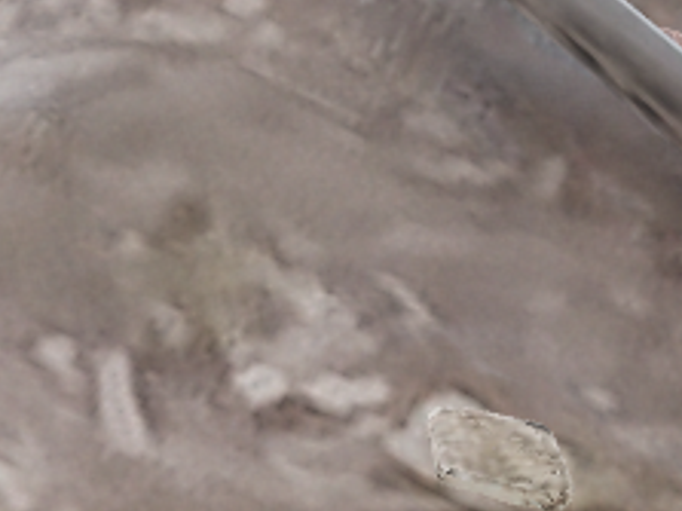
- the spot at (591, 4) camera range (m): 0.528
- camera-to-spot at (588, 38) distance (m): 0.525
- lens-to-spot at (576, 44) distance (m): 0.528
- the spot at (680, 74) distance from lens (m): 0.512
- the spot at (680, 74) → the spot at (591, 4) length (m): 0.024
